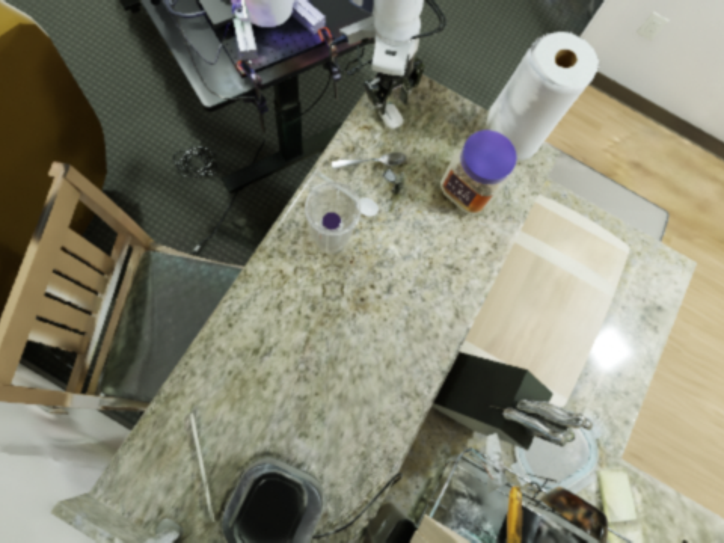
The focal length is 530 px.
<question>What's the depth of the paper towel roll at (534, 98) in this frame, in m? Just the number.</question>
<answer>1.06</answer>
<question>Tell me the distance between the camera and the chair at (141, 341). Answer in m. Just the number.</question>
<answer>1.42</answer>
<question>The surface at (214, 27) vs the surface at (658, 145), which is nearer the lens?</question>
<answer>surface at (214, 27)</answer>
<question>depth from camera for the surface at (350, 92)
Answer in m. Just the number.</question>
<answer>2.40</answer>
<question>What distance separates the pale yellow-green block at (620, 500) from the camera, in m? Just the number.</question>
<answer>1.17</answer>
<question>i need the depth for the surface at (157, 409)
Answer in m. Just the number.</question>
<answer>1.05</answer>
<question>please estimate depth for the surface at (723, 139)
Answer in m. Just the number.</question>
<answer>2.38</answer>
